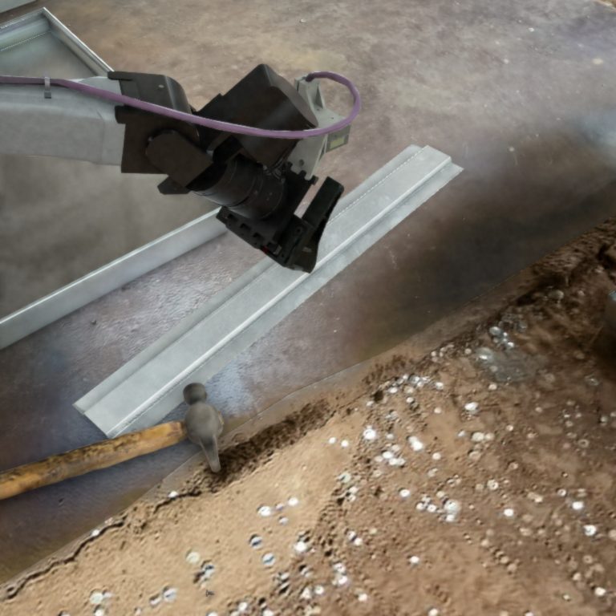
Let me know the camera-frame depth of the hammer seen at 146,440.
That's 776 millimetres.
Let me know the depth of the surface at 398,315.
That's 893 millimetres.
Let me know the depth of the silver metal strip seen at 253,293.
That's 913 millimetres.
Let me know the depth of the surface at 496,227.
That's 976 millimetres.
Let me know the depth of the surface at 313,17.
That's 1314 millimetres.
